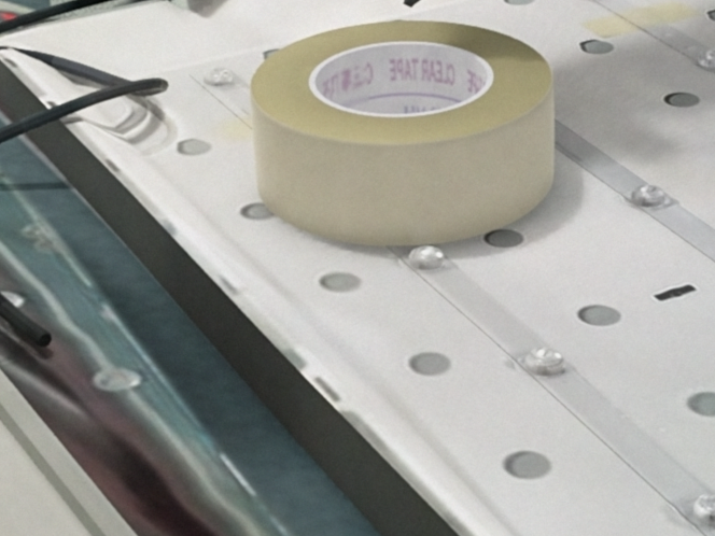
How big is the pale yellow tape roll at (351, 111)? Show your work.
Actual span ≈ 13.0 cm
Edges: (252, 137), (554, 128)
Span in pixels = √((554 - 252)² + (137 - 128)²) = 302 px
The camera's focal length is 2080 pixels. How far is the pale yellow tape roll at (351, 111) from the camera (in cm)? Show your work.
Depth = focal length · actual span / span in pixels = 2080 · 13.0 / 302 = 89.5 cm
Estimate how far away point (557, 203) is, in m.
0.909
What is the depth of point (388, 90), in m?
0.957
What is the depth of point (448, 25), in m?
0.965
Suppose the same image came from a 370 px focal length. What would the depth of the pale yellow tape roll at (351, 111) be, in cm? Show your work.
Depth = focal length · actual span / span in pixels = 370 · 13.0 / 302 = 15.9 cm
